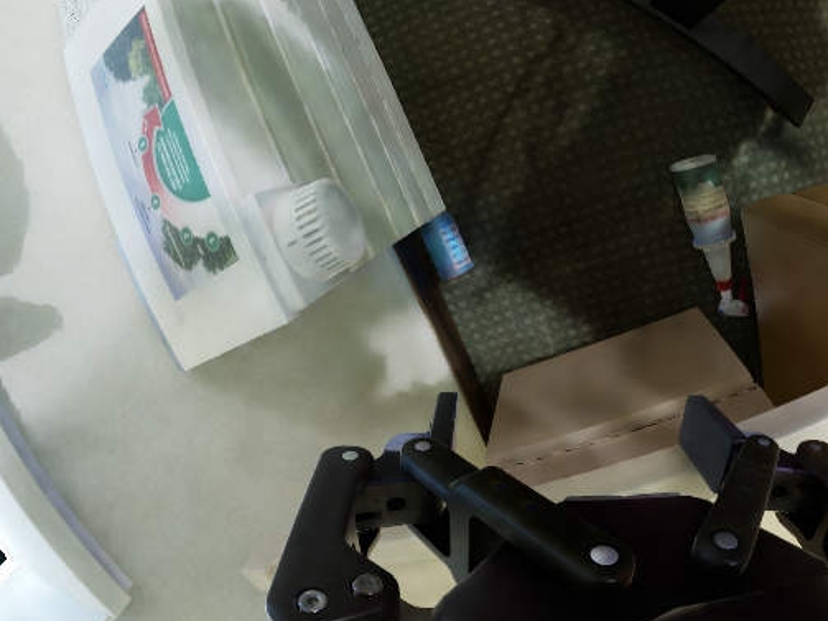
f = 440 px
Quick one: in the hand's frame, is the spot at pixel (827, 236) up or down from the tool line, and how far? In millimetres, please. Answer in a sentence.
For the arm to point straight at the spot at pixel (827, 236), its up/down shift in the gripper frame is 76 millimeters up.

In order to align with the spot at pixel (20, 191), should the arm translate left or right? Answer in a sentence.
The spot at pixel (20, 191) lies to the gripper's left.

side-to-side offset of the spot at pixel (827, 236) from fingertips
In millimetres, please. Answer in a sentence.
I need to move sideways to line up with the spot at pixel (827, 236), and the move is 356 millimeters to the right.

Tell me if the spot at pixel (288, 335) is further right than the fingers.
No

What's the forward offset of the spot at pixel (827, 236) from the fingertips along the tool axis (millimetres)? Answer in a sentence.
The remaining forward travel before the fingers are even with the spot at pixel (827, 236) is 254 millimeters.

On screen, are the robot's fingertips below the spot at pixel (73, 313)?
Yes.

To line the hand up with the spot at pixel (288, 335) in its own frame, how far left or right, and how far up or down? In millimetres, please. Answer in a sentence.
The alignment correction needed for the spot at pixel (288, 335) in the gripper's own frame is 241 millimeters to the left and 49 millimeters down.

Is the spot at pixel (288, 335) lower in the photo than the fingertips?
No.

